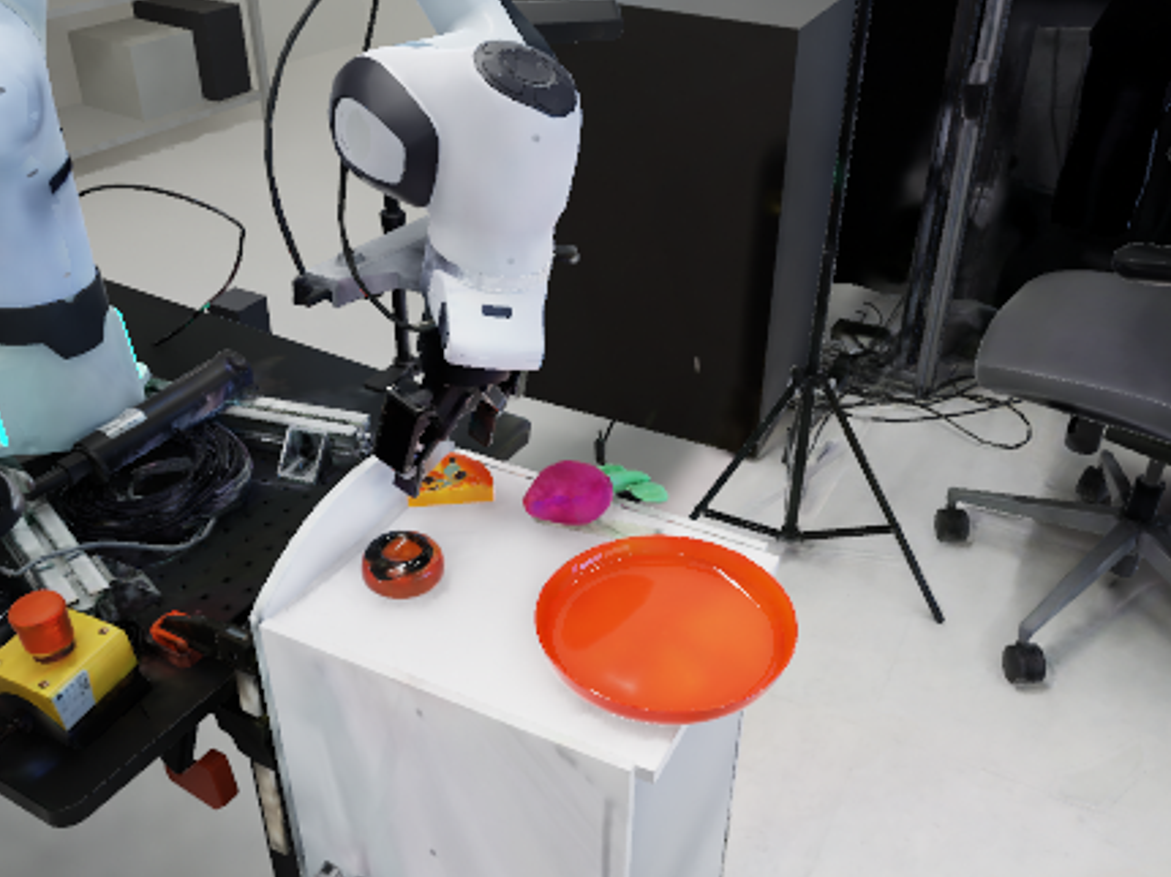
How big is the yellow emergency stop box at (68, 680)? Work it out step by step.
Physical size ≈ 11.4 cm
Edge pixels: (8, 614), (109, 726)
Size in pixels = √((109 − 8)² + (726 − 614)²) = 151 px
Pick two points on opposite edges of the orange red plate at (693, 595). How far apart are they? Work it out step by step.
Physical size ≈ 18.3 cm
Edge pixels: (536, 629), (797, 629)
Size in pixels = 797 − 536 = 261 px
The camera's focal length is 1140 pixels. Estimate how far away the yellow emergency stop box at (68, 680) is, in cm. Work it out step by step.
Depth = focal length × physical size ÷ size in pixels = 1140 × 11.4 ÷ 151 = 86.1 cm
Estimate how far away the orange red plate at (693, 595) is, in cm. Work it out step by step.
Depth = focal length × physical size ÷ size in pixels = 1140 × 18.3 ÷ 261 = 79.9 cm
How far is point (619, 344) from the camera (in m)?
2.47
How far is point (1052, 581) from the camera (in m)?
2.16
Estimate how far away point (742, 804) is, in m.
1.70
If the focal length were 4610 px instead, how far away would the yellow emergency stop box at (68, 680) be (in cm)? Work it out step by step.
Depth = focal length × physical size ÷ size in pixels = 4610 × 11.4 ÷ 151 = 348.0 cm
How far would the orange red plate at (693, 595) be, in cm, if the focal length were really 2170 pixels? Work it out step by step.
Depth = focal length × physical size ÷ size in pixels = 2170 × 18.3 ÷ 261 = 152.1 cm
